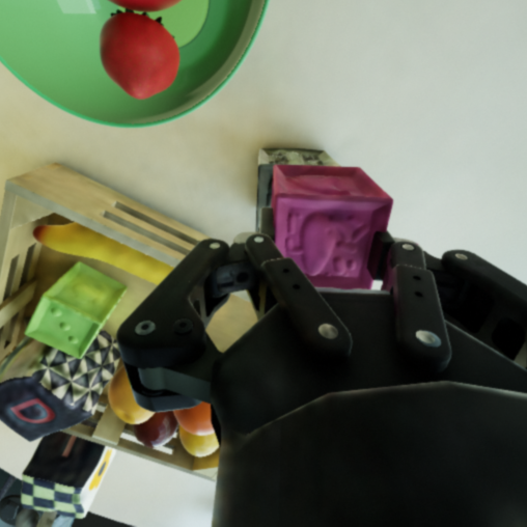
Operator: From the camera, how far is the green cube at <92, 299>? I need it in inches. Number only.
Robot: 10.8
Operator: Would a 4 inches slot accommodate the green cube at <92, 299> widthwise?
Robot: yes
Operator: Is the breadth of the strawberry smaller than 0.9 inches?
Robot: no
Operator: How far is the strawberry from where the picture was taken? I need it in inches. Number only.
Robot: 6.4
